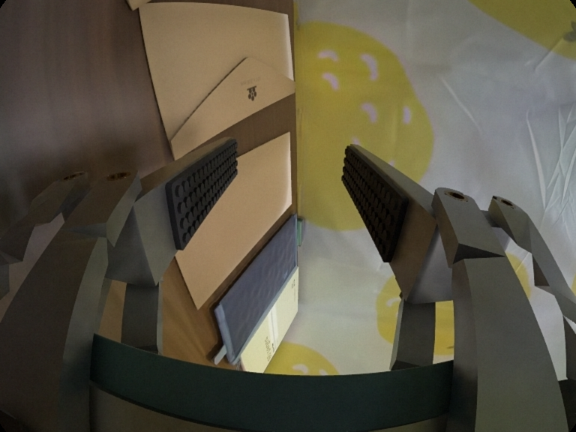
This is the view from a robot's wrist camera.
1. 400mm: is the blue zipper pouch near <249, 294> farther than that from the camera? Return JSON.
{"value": false}
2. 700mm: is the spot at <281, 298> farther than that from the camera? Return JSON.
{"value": false}
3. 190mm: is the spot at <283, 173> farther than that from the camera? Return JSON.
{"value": true}
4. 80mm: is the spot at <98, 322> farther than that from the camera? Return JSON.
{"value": false}
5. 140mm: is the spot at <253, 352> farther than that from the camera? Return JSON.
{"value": true}
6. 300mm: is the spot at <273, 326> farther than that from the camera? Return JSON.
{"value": true}
